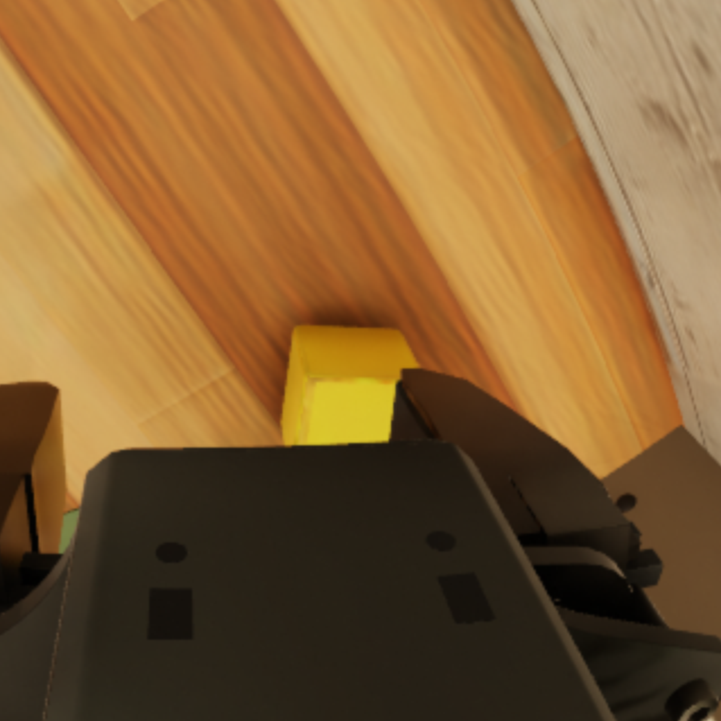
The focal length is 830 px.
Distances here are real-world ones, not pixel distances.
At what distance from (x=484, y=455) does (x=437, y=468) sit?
0.155 ft

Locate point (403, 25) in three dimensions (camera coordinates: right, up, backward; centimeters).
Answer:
(1.2, 7.7, -18.3)

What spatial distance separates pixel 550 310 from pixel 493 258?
0.024m

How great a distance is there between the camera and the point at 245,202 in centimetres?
19.5

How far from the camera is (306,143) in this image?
0.628 ft

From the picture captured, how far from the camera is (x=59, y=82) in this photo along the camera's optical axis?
0.173 meters

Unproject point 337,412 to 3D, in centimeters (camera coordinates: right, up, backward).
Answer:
(-0.5, -1.2, -19.1)

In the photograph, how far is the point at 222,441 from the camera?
22.4 centimetres

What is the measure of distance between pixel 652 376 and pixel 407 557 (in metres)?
0.212

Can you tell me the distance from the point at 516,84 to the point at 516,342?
0.229 feet

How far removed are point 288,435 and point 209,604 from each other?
163 millimetres

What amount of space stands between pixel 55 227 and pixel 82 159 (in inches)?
0.73

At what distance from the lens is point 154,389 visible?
0.213 metres

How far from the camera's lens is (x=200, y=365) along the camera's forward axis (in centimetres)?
21.2

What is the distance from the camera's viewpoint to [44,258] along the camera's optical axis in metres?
0.191

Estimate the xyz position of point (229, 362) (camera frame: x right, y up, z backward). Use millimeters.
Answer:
(-34, -1, -213)

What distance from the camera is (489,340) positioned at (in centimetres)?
22.5

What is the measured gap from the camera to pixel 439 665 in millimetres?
41
